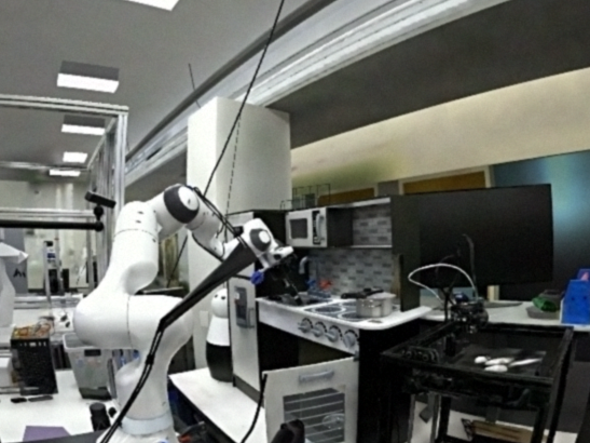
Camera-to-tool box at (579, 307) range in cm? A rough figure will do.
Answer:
74 centimeters
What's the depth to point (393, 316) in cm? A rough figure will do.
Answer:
100 centimeters
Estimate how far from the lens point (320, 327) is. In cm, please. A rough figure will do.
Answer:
107 centimeters
